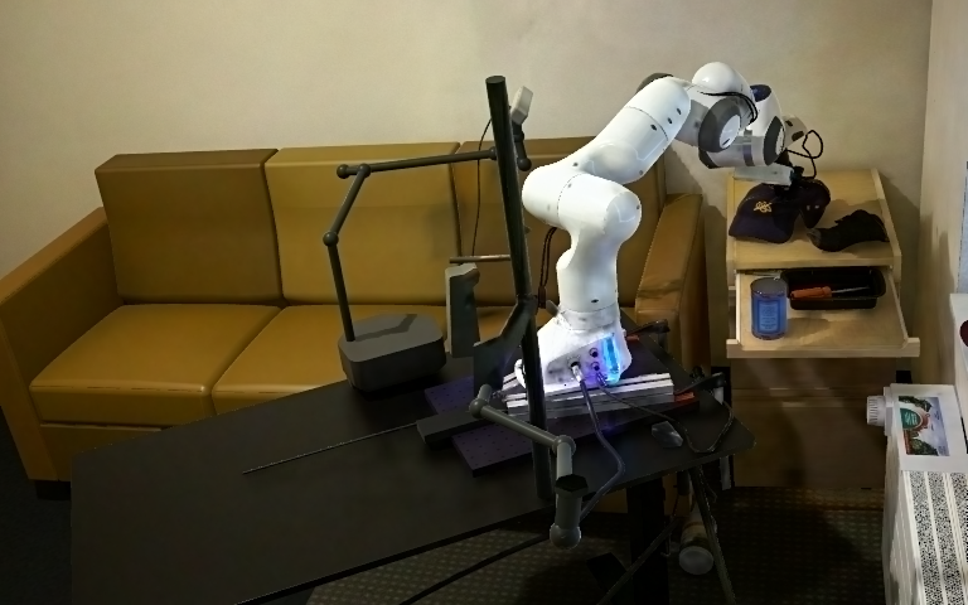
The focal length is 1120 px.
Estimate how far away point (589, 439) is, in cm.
206.7
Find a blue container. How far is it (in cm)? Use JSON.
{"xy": [775, 325], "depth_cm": 237.6}
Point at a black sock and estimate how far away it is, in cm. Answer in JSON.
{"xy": [846, 235], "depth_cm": 261.1}
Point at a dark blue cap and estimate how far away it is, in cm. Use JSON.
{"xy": [778, 217], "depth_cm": 273.2}
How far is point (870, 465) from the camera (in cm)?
283.1
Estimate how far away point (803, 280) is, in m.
2.569
